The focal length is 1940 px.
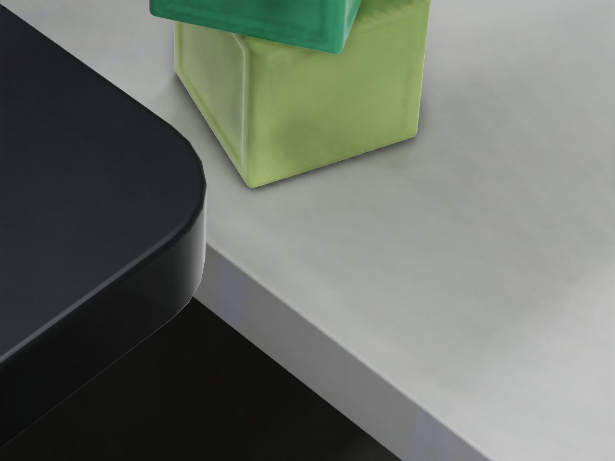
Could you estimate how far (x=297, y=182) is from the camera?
0.554 meters

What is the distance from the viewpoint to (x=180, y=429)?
1.252 m

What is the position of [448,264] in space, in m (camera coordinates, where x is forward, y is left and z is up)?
(0.536, -0.039, -0.009)

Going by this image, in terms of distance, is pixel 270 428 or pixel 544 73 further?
pixel 270 428

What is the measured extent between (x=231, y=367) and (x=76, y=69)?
2.872ft

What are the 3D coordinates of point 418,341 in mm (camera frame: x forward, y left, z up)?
(516, -29, -29)

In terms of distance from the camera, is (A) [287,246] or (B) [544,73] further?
(B) [544,73]

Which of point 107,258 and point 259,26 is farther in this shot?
point 259,26

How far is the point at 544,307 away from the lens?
527mm

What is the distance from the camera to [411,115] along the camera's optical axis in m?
0.559

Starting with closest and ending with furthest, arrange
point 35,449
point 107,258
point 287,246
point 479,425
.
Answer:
1. point 107,258
2. point 479,425
3. point 287,246
4. point 35,449

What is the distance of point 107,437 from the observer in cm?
124.5

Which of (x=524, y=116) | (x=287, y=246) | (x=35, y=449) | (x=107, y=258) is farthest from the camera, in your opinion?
(x=35, y=449)

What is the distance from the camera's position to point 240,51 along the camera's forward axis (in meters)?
0.521

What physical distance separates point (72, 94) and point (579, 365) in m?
0.169

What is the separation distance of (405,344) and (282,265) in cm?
4.2

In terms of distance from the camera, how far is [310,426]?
1.259 meters

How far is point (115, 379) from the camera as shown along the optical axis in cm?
127.7

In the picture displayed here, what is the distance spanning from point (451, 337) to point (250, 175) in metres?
0.076

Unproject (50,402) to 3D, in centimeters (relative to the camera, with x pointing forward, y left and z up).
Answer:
(38.8, 5.1, -3.4)

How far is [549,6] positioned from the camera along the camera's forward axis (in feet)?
2.009

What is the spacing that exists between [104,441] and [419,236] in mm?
731

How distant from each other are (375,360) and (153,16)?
0.149 m
